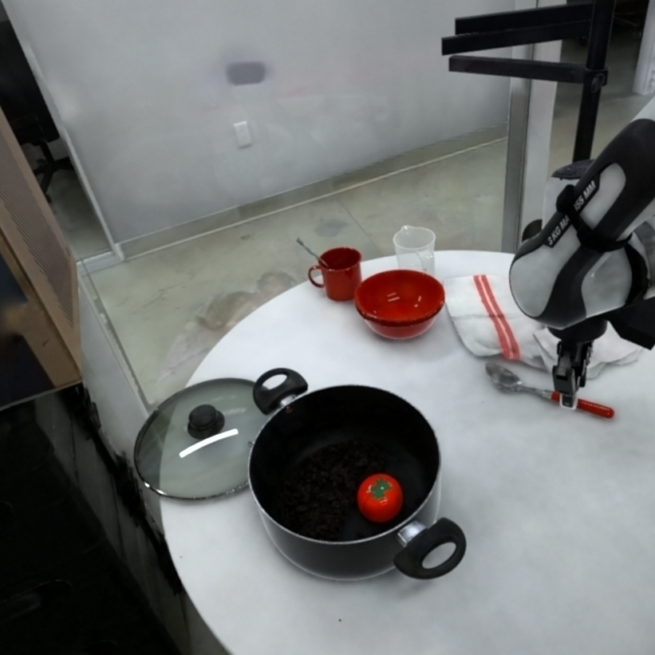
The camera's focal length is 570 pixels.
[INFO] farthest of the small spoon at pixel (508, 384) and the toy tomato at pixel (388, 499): small spoon
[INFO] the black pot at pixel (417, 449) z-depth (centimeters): 81.2
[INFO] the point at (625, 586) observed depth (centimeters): 66.2
